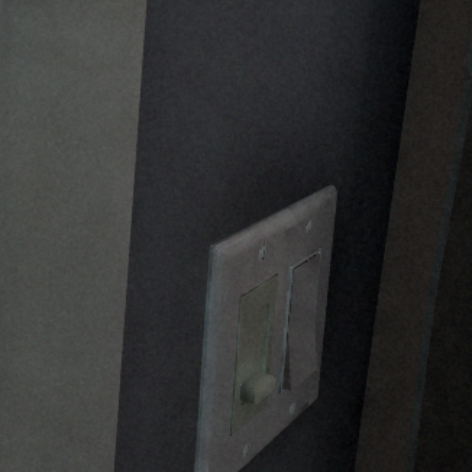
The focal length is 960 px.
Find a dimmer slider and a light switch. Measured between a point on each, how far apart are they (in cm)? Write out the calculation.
Dimmer slider: pixel (256, 390), depth ≈ 43.0 cm
Light switch: pixel (307, 278), depth ≈ 47.3 cm
Gap in the image plane ≈ 5.0 cm
Depth gap = 47.3 - 43.0 = 4.3 cm
Straight-line distance = √(gap in the image plane² + depth gap²) = √(5.0² + 4.3²) = 6.6 cm
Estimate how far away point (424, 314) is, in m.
0.490
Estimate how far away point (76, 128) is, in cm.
26.1
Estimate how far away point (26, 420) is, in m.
0.268
